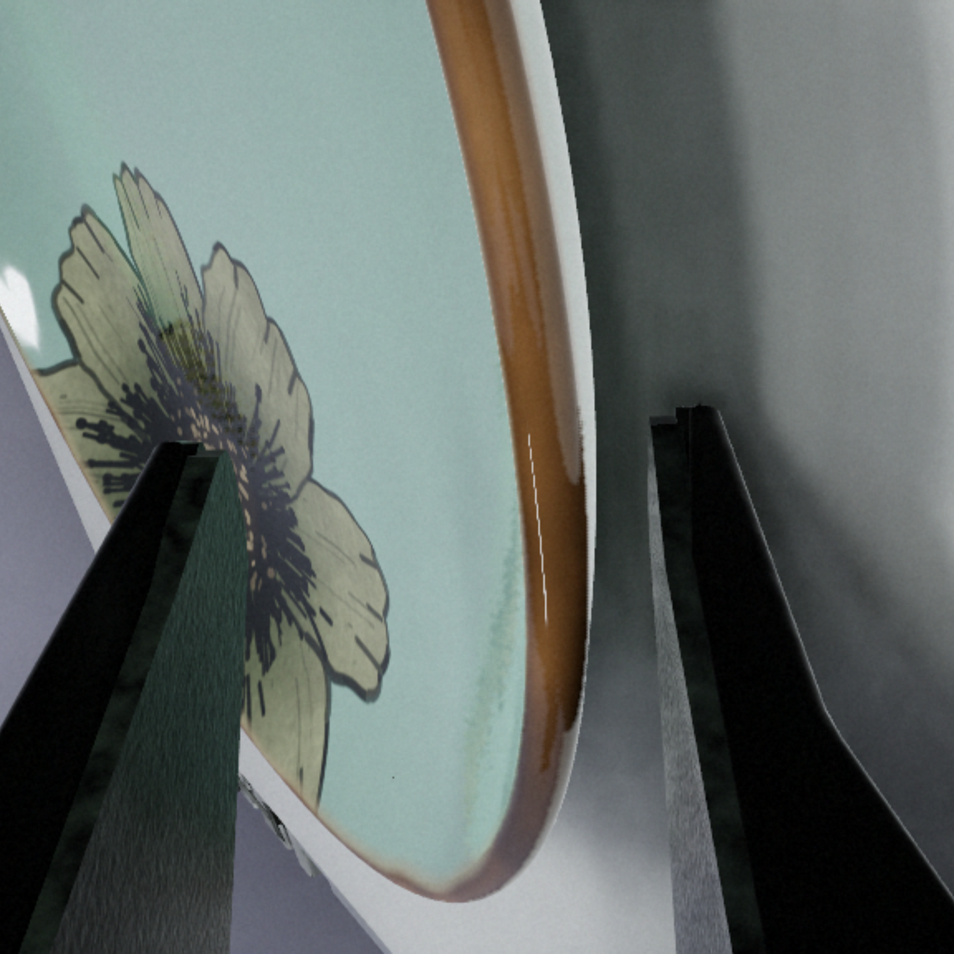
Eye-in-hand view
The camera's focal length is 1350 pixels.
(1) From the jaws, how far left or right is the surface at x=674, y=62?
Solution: 0.5 inches to the right.
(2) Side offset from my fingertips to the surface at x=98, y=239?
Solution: 2.6 inches to the left.
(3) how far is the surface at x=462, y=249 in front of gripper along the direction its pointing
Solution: 0.7 inches.
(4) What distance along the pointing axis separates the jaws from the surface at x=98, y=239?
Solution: 4.2 inches.
